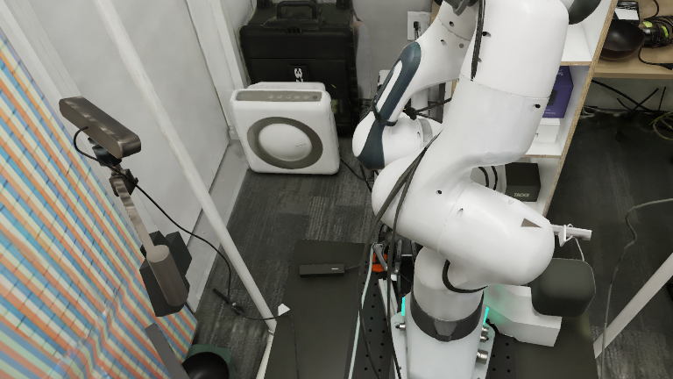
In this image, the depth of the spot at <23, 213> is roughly 4 feet.
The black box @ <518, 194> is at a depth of 6 feet.
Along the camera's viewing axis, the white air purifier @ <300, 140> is 8 feet out.
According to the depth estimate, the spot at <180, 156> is 4 feet from the camera.
